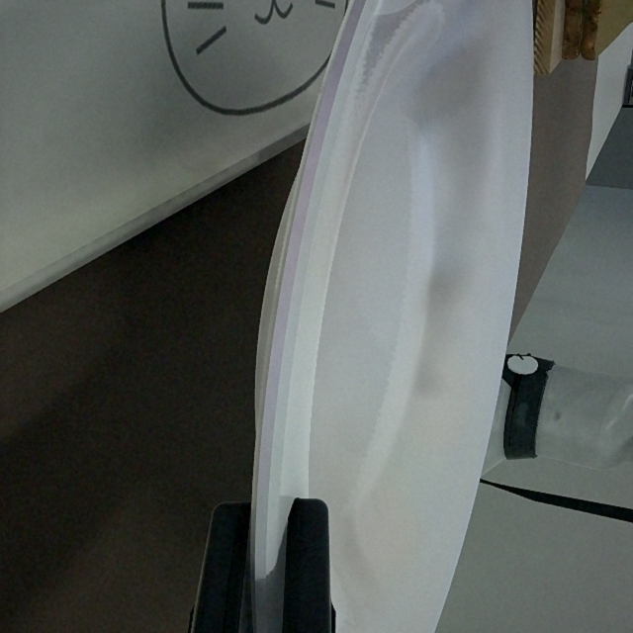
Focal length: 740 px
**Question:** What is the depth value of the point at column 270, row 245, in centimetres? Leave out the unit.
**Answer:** 26.8

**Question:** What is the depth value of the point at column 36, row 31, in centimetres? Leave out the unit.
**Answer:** 15.5

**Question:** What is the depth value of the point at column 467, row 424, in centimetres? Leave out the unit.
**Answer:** 28.1

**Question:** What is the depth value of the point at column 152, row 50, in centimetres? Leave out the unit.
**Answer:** 18.8

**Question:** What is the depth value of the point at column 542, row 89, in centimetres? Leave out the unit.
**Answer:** 68.7

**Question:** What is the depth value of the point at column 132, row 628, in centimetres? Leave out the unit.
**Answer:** 23.3

